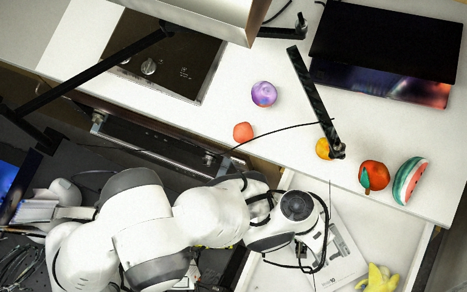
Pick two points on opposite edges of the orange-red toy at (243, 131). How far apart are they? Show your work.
Real size ≈ 5.2 cm
Opposite edges: (233, 136), (252, 128)
Size in the image = √((252 − 233)² + (136 − 128)²) = 21 px
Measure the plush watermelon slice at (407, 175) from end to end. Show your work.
Real size ≈ 11.9 cm
Opposite edges: (394, 200), (418, 156)
Size in the image = √((418 − 394)² + (200 − 156)²) = 50 px
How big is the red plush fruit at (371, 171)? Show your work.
Real size ≈ 7.6 cm
Opposite edges: (367, 160), (379, 190)
Size in the image = √((379 − 367)² + (190 − 160)²) = 32 px
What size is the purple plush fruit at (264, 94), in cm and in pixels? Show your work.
Real size ≈ 6.6 cm
Opposite edges: (264, 81), (264, 107)
Size in the image = 107 − 81 = 26 px
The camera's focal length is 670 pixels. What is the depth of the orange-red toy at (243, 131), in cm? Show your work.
Distance = focal length × real size ÷ size in the image = 670 × 5.2 ÷ 21 = 165.9 cm
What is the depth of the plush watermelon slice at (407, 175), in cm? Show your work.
Distance = focal length × real size ÷ size in the image = 670 × 11.9 ÷ 50 = 159.5 cm
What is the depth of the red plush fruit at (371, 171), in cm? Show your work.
Distance = focal length × real size ÷ size in the image = 670 × 7.6 ÷ 32 = 159.1 cm
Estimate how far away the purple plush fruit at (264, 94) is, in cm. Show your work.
Distance = focal length × real size ÷ size in the image = 670 × 6.6 ÷ 26 = 170.1 cm
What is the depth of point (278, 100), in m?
1.720
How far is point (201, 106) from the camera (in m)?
1.743
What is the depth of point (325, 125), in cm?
150.8
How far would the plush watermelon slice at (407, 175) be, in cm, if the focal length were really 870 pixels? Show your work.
Distance = focal length × real size ÷ size in the image = 870 × 11.9 ÷ 50 = 207.1 cm
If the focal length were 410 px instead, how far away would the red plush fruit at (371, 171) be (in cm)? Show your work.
Distance = focal length × real size ÷ size in the image = 410 × 7.6 ÷ 32 = 97.4 cm
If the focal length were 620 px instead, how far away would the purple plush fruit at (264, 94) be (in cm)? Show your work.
Distance = focal length × real size ÷ size in the image = 620 × 6.6 ÷ 26 = 157.4 cm
